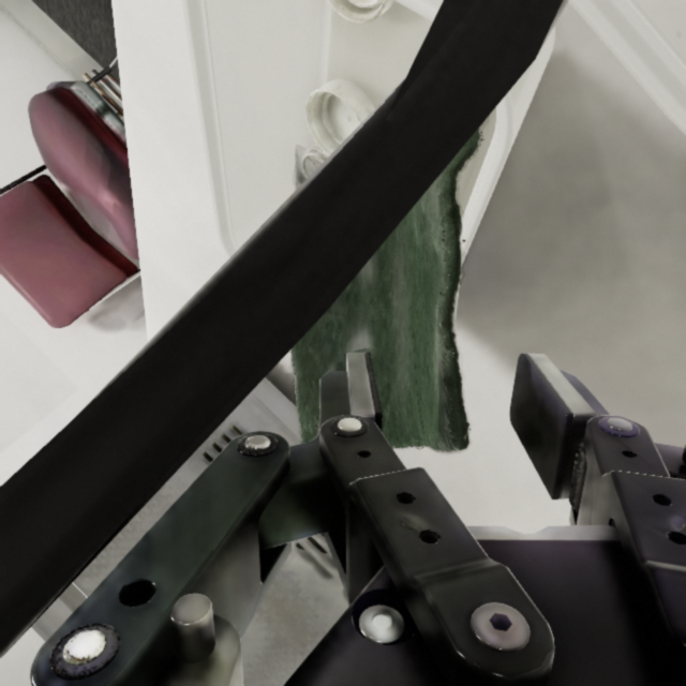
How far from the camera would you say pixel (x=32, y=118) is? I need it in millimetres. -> 1759 millimetres.
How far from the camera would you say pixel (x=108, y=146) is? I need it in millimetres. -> 1578 millimetres.
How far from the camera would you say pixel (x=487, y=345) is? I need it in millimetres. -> 292 millimetres.
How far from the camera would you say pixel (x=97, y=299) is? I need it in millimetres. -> 1844 millimetres.
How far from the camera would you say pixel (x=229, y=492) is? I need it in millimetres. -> 99 millimetres.
